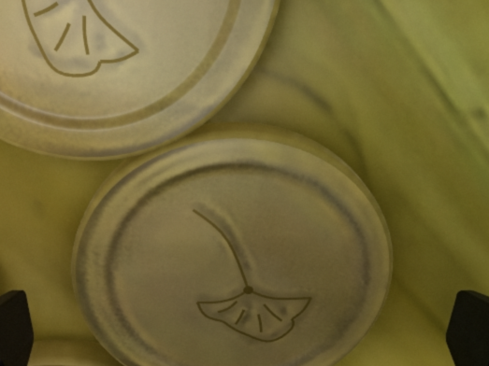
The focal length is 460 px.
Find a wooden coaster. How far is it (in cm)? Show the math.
Location: (254, 265)
Endpoints: (74, 245), (391, 245)
Apparent size = 391 − 74 = 317 px
Real size ≈ 7.5 cm
Distance from the camera = focal length × real size / apparent size = 460 × 7.5 / 317 = 10.9 cm
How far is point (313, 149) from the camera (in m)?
0.100
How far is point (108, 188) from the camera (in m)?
0.103
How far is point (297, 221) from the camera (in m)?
0.108
